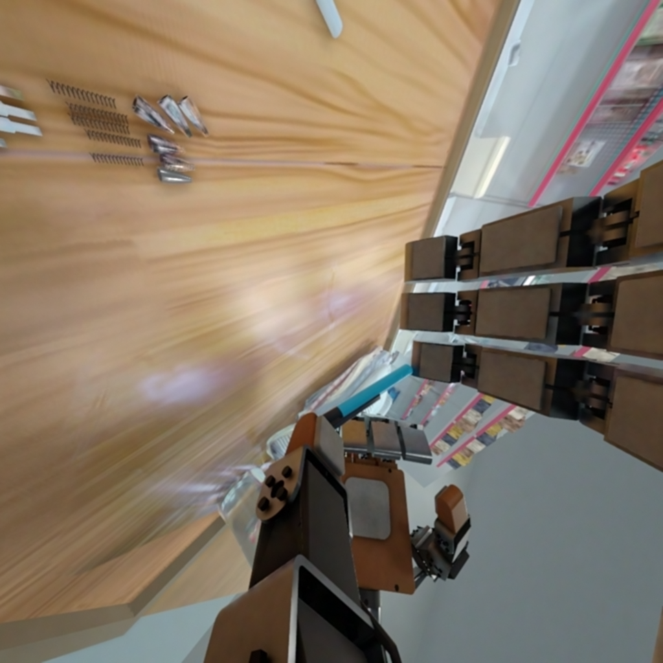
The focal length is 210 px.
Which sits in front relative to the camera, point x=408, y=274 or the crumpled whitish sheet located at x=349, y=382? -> point x=408, y=274
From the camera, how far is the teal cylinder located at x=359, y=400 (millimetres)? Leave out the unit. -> 139
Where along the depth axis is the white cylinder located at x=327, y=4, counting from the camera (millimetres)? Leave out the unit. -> 147
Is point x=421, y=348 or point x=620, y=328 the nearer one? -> point x=620, y=328
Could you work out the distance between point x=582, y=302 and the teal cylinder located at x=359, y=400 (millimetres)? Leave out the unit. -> 126
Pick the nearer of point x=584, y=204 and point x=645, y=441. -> point x=645, y=441
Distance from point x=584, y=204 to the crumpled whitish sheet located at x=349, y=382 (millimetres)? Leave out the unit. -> 448
